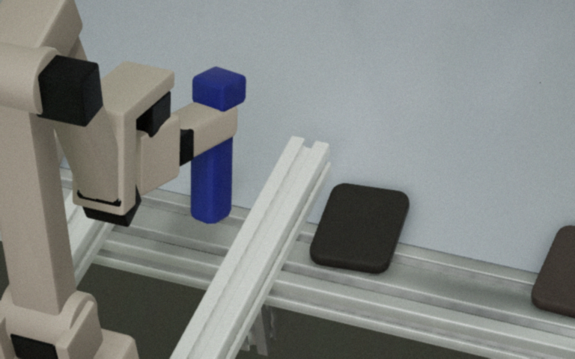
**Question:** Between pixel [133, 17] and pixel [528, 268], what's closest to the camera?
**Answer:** pixel [528, 268]

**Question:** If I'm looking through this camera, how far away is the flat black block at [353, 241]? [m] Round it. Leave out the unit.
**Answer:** 1.3

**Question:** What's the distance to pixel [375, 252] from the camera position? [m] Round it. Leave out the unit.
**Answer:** 1.3

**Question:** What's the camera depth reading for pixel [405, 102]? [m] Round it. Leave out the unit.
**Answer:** 1.4

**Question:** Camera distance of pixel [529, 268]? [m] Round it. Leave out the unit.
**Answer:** 1.3

